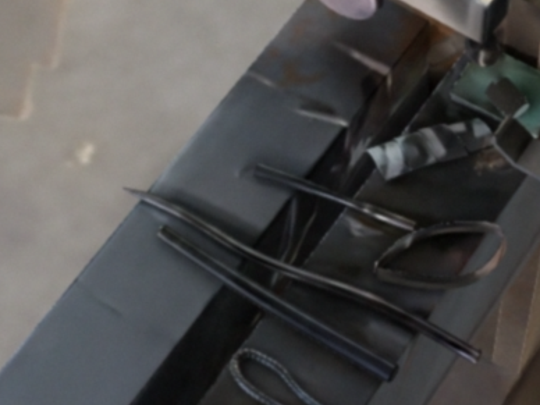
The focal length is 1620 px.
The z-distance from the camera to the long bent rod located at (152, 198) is 1.9 m.
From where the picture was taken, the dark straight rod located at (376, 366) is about 1.8 m away.
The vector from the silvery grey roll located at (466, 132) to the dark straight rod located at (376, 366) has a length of 0.3 m.
